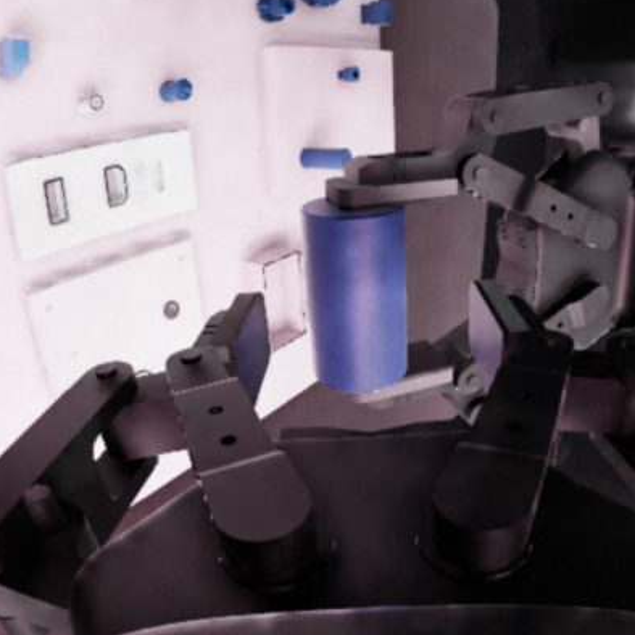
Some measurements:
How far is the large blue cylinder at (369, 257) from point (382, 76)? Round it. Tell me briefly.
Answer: ~33 centimeters
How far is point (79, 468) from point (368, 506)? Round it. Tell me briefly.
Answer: ~5 centimeters
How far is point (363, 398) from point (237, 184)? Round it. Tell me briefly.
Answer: ~21 centimeters
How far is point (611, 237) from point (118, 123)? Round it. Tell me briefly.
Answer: ~25 centimeters
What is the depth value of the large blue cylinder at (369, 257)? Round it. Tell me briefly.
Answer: Around 15 centimeters.
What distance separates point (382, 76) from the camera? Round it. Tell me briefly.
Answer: 42 centimeters or so.
